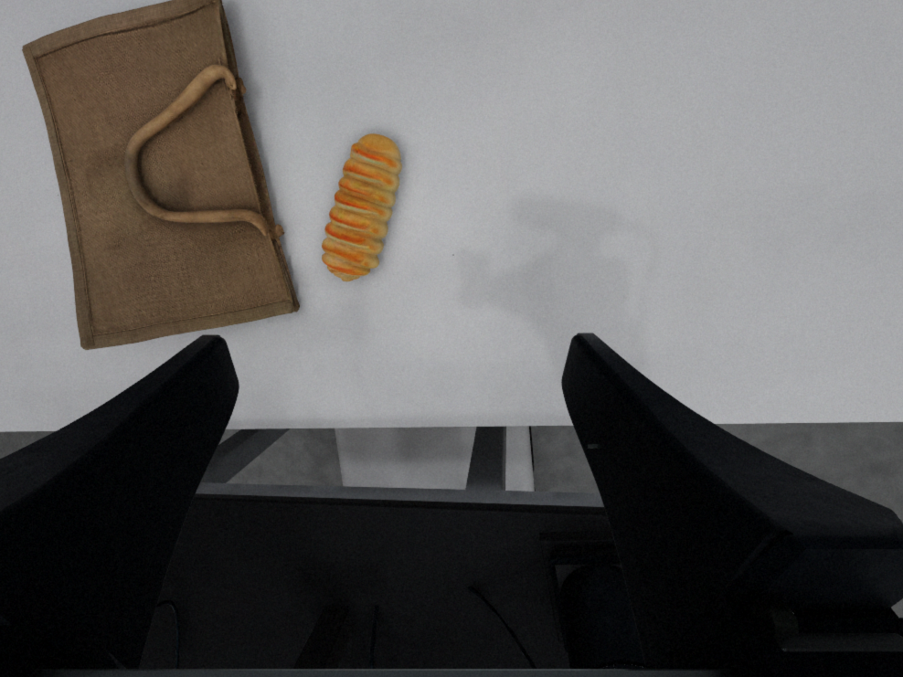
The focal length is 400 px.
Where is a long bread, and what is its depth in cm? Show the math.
Pixel: (349, 261)
Endpoints: (342, 280), (382, 135)
Apparent size = √((382 - 342)² + (280 - 135)²) = 150 px
Actual size ≈ 16.3 cm
Depth = focal length × actual size / apparent size = 400 × 16.3 / 150 = 43.5 cm
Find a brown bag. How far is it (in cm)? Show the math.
Pixel: (138, 143)
Endpoints: (126, 11), (191, 331)
Apparent size = √((191 - 126)² + (331 - 11)²) = 327 px
Actual size ≈ 36.7 cm
Depth = focal length × actual size / apparent size = 400 × 36.7 / 327 = 44.9 cm
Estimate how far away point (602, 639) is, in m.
0.274
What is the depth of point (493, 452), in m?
0.507
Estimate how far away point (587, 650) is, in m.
0.275
